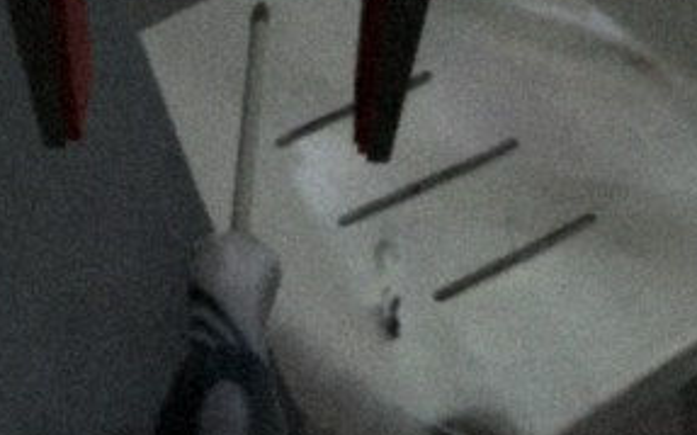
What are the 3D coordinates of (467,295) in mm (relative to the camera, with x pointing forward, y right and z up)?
(824, 69, -45)

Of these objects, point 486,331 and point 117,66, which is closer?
point 117,66

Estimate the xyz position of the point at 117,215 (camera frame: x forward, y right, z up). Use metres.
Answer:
(0.443, -0.073, 0.001)

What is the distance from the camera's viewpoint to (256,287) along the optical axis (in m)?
0.396

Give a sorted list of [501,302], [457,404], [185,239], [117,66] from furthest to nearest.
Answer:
[501,302] → [457,404] → [117,66] → [185,239]

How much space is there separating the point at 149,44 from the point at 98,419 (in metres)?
0.576

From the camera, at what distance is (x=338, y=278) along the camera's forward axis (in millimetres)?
824

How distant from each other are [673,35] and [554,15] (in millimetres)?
82

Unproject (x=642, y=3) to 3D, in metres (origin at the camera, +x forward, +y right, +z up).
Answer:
(0.984, 0.200, 0.145)

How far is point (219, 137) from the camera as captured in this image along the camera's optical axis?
891mm

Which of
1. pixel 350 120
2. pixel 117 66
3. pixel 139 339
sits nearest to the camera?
pixel 139 339

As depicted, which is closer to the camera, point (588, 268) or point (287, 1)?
point (588, 268)

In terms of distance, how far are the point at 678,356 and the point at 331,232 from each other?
212 millimetres

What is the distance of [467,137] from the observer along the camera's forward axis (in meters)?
0.929

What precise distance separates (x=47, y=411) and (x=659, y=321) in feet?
1.645

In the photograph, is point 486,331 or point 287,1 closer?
point 486,331

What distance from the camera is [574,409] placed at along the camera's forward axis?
0.769 meters

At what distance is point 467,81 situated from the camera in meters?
0.963

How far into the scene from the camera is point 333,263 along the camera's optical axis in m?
0.831

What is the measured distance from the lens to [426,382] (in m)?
0.777

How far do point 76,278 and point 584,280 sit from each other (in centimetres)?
47.4

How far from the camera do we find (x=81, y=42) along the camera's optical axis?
0.949 ft

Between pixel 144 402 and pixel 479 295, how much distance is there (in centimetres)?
44.7
